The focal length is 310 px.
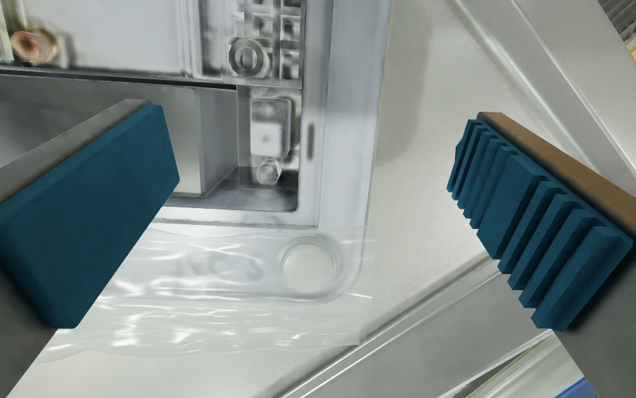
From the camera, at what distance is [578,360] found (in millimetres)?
47

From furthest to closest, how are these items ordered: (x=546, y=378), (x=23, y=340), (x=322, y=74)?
1. (x=546, y=378)
2. (x=322, y=74)
3. (x=23, y=340)

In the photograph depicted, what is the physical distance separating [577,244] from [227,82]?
0.379 feet

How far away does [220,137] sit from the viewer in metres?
0.15

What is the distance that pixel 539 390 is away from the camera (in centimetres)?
27.0

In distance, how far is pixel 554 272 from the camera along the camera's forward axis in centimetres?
5.0

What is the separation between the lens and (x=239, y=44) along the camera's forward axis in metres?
0.11

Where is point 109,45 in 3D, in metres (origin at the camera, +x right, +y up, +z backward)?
(-0.079, 0.058, -0.119)

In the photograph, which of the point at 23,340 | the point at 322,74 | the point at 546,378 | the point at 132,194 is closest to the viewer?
the point at 23,340

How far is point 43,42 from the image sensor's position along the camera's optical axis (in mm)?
117

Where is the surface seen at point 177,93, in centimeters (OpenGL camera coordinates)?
(-5.5, 4.1, -12.2)

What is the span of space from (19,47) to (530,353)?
0.39 m

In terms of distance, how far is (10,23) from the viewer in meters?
0.11

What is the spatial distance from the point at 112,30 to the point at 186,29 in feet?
0.09

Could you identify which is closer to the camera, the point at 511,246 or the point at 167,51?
the point at 511,246

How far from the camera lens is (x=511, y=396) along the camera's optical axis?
0.28 metres

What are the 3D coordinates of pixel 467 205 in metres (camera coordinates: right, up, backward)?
(0.036, -0.002, -0.076)

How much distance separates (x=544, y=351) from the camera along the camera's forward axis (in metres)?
0.27

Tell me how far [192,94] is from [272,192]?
0.176 feet

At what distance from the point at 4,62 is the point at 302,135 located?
0.11 m

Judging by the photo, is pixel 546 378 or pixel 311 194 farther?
pixel 546 378

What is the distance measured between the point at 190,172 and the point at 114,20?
6.1 centimetres

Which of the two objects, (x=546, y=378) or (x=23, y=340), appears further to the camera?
(x=546, y=378)
